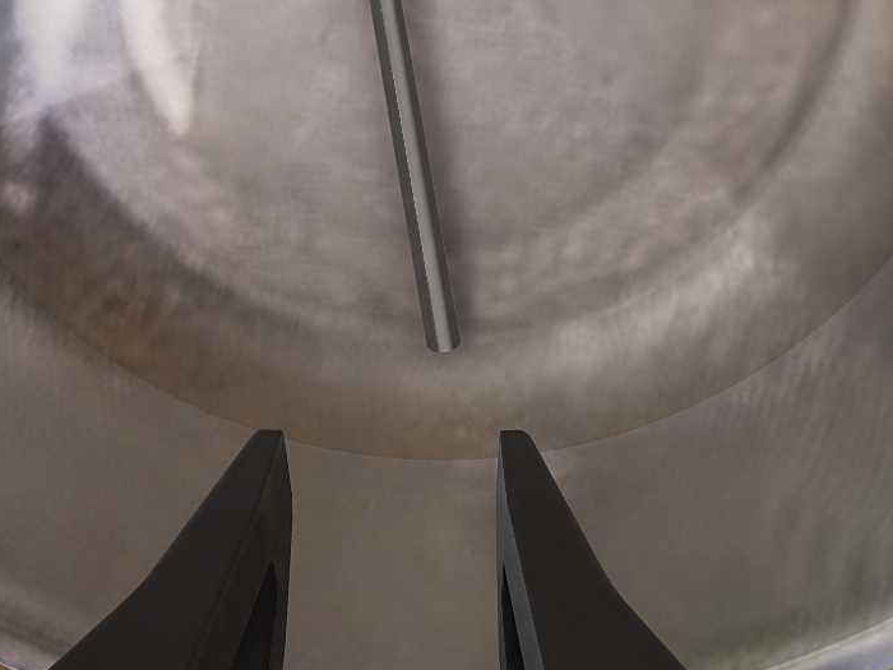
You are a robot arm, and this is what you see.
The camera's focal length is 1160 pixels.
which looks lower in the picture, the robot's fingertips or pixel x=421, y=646 pixel x=421, y=646
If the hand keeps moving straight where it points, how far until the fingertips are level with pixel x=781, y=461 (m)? 0.07 meters
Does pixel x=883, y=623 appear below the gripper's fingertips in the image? yes
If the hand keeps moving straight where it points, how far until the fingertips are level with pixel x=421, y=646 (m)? 0.04 meters
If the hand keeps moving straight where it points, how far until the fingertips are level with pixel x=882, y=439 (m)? 0.06 meters
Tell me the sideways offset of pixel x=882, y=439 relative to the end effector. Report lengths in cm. right: 9 centimeters
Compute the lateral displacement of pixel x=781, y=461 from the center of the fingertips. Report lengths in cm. right: 7 centimeters
